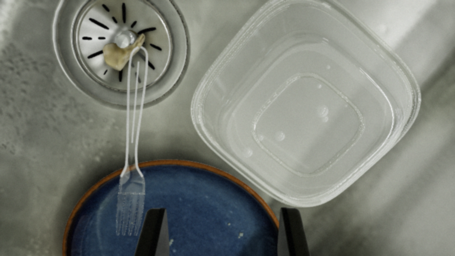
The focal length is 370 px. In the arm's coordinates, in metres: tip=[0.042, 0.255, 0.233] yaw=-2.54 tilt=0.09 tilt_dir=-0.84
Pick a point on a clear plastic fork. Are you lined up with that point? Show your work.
Clear plastic fork: at (130, 189)
Spot straight below the gripper: (228, 99)
Gap right in the picture ≈ -0.087 m
Gap up in the picture ≈ -0.087 m
Picture right, in the arm's axes = (cos(yaw), sin(yaw)) = (cos(-2.54), sin(-2.54)) = (-0.824, -0.566)
Picture up, in the arm's axes = (-sin(yaw), cos(yaw)) = (0.566, -0.824)
Move = gap right × picture right + gap up × picture up = -0.087 × (-0.824, -0.566) + (-0.087) × (0.566, -0.824) = (0.022, 0.121) m
New position = tip + move = (0.042, 0.255) + (0.022, 0.121) = (0.064, 0.376) m
Length of the move = √(0.022² + 0.121²) = 0.123 m
Lined up (within 0.02 m)? 0.123 ≥ 0.02, so no
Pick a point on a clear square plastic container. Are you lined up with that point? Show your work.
Clear square plastic container: at (297, 73)
Spot straight below the gripper: (228, 99)
Gap right in the picture ≈ 0.049 m
Gap up in the picture ≈ 0.021 m
Picture right, in the arm's axes = (cos(yaw), sin(yaw)) = (cos(-2.54), sin(-2.54)) = (-0.824, -0.566)
Picture up, in the arm's axes = (-sin(yaw), cos(yaw)) = (0.566, -0.824)
Move = gap right × picture right + gap up × picture up = 0.049 × (-0.824, -0.566) + 0.021 × (0.566, -0.824) = (-0.028, -0.045) m
New position = tip + move = (0.042, 0.255) + (-0.028, -0.045) = (0.014, 0.210) m
Length of the move = √((-0.028)² + (-0.045)²) = 0.053 m
Lined up (within 0.02 m)? 0.053 ≥ 0.02, so no
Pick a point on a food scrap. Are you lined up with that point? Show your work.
Food scrap: at (118, 56)
Spot straight below the gripper: (228, 99)
Gap right in the picture ≈ -0.104 m
Gap up in the picture ≈ 0.018 m
Picture right, in the arm's axes = (cos(yaw), sin(yaw)) = (cos(-2.54), sin(-2.54)) = (-0.824, -0.566)
Picture up, in the arm's axes = (-sin(yaw), cos(yaw)) = (0.566, -0.824)
Move = gap right × picture right + gap up × picture up = -0.104 × (-0.824, -0.566) + 0.018 × (0.566, -0.824) = (0.096, 0.044) m
New position = tip + move = (0.042, 0.255) + (0.096, 0.044) = (0.138, 0.299) m
Length of the move = √(0.096² + 0.044²) = 0.106 m
Lined up (within 0.02 m)? 0.106 ≥ 0.02, so no
